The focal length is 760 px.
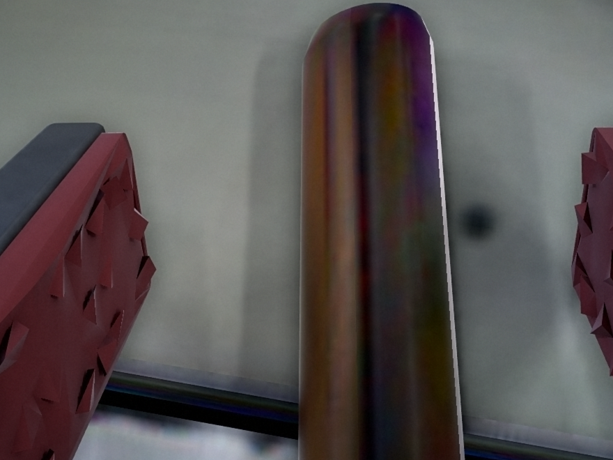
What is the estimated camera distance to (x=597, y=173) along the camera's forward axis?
0.064 metres

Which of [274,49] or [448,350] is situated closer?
[448,350]

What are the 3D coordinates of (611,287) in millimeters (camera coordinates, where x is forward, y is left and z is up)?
(61, -25, -5)

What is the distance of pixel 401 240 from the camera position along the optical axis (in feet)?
0.228

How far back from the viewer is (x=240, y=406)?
86mm

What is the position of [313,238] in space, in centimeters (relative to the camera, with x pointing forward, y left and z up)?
(7.4, -0.1, -0.1)

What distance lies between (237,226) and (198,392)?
1.9 cm

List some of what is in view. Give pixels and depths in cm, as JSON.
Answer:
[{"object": "brown handled awl", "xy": [366, 141], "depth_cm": 7.4}]

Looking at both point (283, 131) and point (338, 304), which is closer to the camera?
point (338, 304)

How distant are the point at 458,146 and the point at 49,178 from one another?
4.7 centimetres

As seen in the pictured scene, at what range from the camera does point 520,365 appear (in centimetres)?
7.7

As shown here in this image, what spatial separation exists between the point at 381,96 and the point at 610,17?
0.124 ft

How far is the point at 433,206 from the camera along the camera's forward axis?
7.3cm

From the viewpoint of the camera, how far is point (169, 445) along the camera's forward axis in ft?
0.255

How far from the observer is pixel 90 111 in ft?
0.305

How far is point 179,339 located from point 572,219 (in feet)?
0.148

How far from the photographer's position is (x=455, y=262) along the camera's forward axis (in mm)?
82
